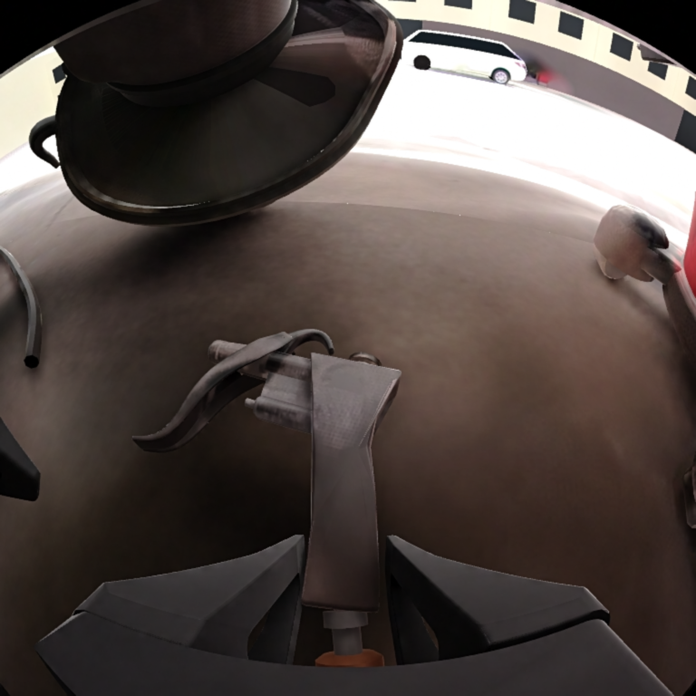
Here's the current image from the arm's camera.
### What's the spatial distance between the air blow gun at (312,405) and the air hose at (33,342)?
11 inches

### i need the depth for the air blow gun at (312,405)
5 inches

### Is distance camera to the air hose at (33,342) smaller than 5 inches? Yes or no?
no

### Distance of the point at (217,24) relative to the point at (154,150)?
5 inches

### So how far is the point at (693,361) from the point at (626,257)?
5 inches

